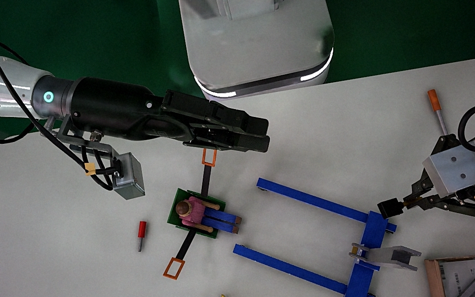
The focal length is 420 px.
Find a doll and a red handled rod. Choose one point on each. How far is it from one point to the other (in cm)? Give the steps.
Doll: pixel (191, 213), depth ≈ 73.0 cm
Red handled rod: pixel (140, 233), depth ≈ 78.3 cm
Offset across the image ≈ 11.1 cm
Depth offset = 78.3 − 73.0 = 5.3 cm
Straight-line distance = √(offset across the image² + depth offset²) = √(11.1² + 5.3²) = 12.3 cm
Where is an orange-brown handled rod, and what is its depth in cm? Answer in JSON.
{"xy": [432, 97], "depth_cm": 77.8}
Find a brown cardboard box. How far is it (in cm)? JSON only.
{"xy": [438, 283], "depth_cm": 66.6}
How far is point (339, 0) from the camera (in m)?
1.692
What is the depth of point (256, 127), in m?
0.487
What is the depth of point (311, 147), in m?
0.796
